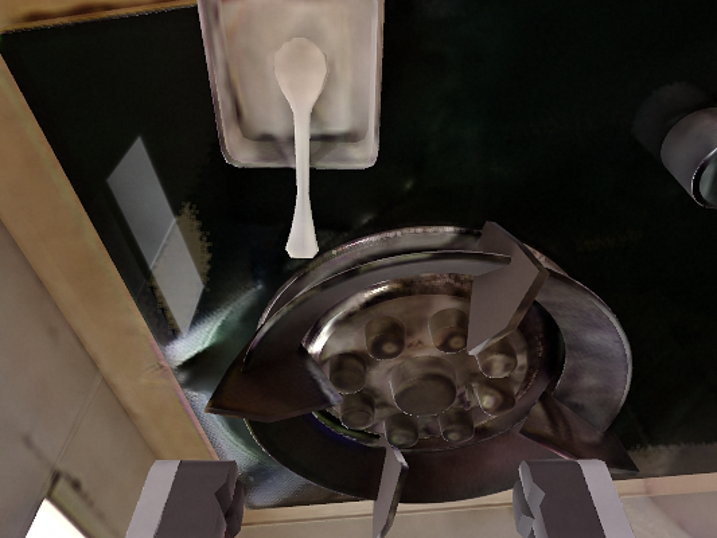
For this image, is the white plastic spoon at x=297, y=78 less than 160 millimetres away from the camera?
no
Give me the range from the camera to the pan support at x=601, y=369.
32.2 centimetres
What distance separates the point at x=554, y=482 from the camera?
9.4 centimetres
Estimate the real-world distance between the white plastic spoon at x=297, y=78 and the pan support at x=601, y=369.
24.6 centimetres
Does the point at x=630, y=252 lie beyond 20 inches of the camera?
no
